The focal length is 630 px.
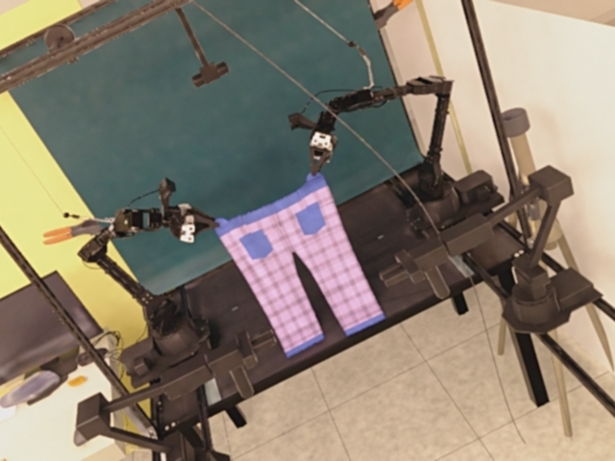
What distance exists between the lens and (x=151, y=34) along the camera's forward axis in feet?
6.566

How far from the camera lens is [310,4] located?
208.9 cm

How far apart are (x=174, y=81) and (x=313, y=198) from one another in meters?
0.677

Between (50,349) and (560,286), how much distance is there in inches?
67.47

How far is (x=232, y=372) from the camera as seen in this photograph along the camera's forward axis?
1.424 meters

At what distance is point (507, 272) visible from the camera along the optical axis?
193.9 centimetres

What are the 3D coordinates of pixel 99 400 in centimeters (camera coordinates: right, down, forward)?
(-46.1, 37.8, 138.8)

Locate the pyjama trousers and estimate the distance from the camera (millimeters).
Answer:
(301,230), 1823 millimeters

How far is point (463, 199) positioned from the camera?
6.719 ft

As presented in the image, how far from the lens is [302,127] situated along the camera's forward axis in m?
1.819

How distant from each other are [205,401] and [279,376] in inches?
8.99

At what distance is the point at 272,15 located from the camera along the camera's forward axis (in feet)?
6.807

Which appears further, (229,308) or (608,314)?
(229,308)

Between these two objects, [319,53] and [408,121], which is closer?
[319,53]

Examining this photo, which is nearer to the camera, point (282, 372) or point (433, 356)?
point (282, 372)

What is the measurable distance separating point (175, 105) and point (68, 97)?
13.36 inches

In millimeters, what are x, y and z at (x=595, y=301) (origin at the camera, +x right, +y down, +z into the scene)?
(700, 172, 1550)

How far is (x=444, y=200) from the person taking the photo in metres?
1.993
